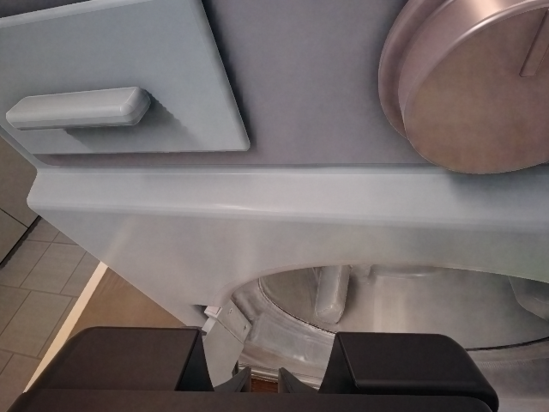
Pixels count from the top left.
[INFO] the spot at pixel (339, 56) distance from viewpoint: 8 cm.
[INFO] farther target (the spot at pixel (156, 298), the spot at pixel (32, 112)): The spot at pixel (156, 298).
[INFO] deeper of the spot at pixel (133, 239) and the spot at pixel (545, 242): The spot at pixel (133, 239).
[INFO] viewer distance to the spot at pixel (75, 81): 9 cm.
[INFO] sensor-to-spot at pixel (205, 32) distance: 8 cm.
